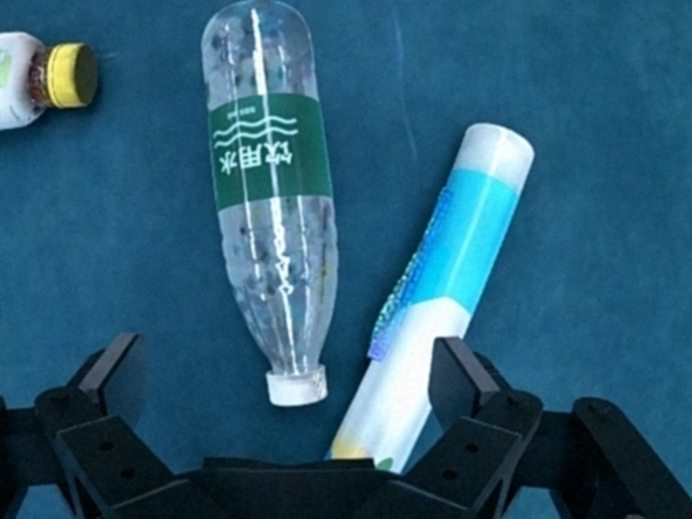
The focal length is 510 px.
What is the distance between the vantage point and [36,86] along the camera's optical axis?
257 millimetres

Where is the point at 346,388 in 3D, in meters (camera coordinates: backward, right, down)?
(-0.314, 0.001, 0.080)

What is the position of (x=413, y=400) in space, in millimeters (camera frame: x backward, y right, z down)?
(-274, 38, 77)

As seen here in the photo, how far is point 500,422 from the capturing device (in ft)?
0.324

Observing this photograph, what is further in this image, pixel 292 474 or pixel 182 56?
pixel 182 56

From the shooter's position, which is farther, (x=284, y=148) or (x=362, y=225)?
(x=362, y=225)

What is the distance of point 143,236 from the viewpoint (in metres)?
0.304

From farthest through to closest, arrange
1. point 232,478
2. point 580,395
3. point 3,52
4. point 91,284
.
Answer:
point 580,395
point 91,284
point 3,52
point 232,478

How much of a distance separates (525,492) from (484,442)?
296mm

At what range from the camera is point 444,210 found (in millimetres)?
292

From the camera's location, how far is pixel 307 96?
26.5cm

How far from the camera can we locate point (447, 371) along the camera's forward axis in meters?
0.135

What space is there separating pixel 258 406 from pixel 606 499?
0.828 ft

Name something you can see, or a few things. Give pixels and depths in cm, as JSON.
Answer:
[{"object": "clear bottle", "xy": [296, 300], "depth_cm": 25.4}]

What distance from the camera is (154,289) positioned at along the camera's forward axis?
0.303 meters

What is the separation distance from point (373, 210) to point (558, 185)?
13.6 centimetres

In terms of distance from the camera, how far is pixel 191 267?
307 mm

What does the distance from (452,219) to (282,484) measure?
0.749ft
